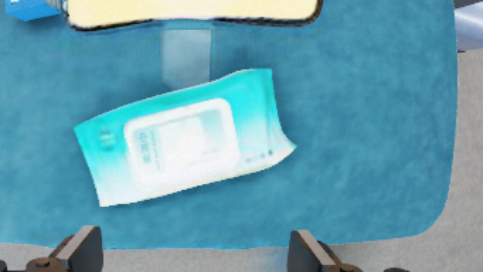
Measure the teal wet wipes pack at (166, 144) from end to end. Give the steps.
Real size ≈ 20.5 cm
Edge pixels: (89, 168), (277, 112)
Size in the image = √((277 - 89)² + (168 - 112)²) = 196 px
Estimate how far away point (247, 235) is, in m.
0.377
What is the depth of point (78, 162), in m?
0.358
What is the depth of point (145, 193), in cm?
32.4
